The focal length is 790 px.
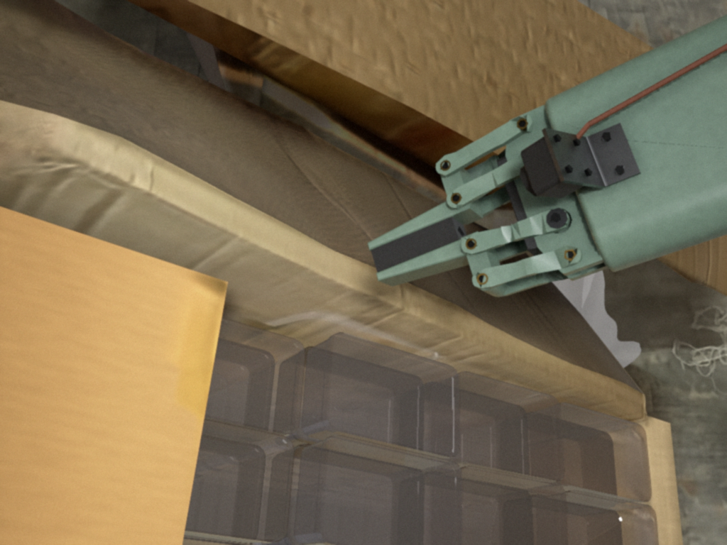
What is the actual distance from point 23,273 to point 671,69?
0.349m

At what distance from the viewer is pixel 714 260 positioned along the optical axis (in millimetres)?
822

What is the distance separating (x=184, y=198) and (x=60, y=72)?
0.457 feet

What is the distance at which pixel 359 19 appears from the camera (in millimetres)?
564

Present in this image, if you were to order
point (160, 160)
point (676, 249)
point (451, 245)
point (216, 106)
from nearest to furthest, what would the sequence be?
point (676, 249), point (451, 245), point (160, 160), point (216, 106)

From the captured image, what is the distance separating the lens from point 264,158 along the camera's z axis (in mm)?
633

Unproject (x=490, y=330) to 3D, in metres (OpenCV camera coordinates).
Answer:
(0.102, 0.047, 0.636)

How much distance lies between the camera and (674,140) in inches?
14.51

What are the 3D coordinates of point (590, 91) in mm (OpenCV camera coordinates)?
(112, -90, 391)

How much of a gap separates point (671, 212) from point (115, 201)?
316mm

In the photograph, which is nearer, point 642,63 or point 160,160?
point 642,63

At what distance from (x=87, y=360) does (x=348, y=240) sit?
0.715 ft

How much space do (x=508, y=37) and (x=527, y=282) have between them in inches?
12.84

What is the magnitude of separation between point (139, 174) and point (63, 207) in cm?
5.7

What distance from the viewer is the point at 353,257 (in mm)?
555

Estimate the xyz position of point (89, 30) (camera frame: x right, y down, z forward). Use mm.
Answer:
(-218, -194, 630)

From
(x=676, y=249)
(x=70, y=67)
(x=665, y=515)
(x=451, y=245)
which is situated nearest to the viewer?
(x=676, y=249)

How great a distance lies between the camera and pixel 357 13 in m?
0.564

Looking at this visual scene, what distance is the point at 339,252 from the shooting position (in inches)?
21.60

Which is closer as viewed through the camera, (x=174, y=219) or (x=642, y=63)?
(x=642, y=63)

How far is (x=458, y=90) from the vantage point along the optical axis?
2.000 ft

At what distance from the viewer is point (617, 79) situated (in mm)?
386

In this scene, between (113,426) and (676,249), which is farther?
(113,426)
